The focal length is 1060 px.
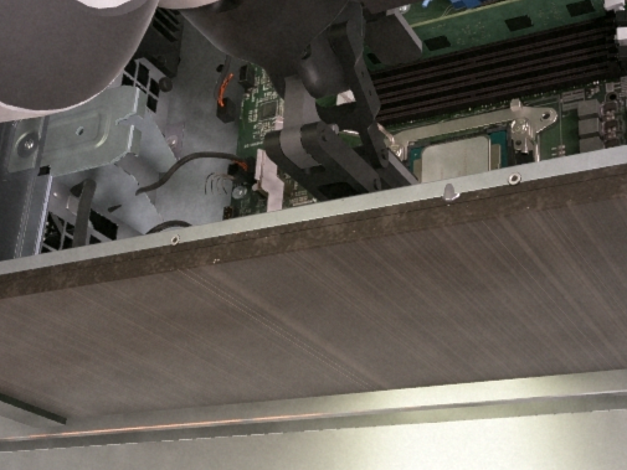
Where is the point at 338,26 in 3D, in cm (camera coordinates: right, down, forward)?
(1.0, -8.5, 43.4)

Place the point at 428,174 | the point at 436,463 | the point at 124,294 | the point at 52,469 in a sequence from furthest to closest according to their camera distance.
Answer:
the point at 52,469 → the point at 428,174 → the point at 436,463 → the point at 124,294

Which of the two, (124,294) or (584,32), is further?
(584,32)

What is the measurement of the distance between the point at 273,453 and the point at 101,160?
17.9 cm

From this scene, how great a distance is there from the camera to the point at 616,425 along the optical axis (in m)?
0.475

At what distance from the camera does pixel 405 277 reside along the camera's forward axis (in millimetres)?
400

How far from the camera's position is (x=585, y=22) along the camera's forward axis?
0.536 metres

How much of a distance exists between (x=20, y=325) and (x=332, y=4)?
0.679 ft

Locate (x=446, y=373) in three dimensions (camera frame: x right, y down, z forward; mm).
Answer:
(63, 66, 505)

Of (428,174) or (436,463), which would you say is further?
(428,174)

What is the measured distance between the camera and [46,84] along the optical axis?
0.862 feet

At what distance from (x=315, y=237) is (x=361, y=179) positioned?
68 millimetres

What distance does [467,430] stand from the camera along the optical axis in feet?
1.670

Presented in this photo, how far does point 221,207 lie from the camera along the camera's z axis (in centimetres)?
62.7

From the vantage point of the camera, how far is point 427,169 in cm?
54.6

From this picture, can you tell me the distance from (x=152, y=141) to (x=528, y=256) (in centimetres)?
31.3

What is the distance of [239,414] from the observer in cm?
57.7
